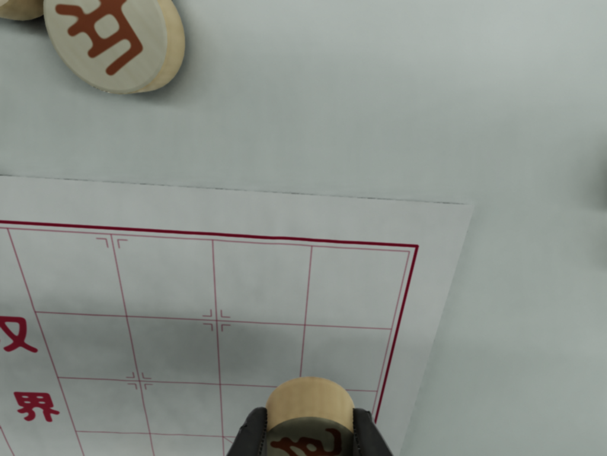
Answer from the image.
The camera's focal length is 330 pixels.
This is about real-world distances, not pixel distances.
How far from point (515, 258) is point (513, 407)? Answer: 0.072 meters.
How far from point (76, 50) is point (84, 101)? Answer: 0.019 meters.
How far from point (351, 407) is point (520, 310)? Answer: 0.071 meters.
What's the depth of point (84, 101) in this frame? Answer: 0.086 meters.
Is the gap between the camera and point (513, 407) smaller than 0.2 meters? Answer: Yep.
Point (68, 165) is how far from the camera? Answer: 0.093 meters.
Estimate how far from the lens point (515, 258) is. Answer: 0.106 meters.
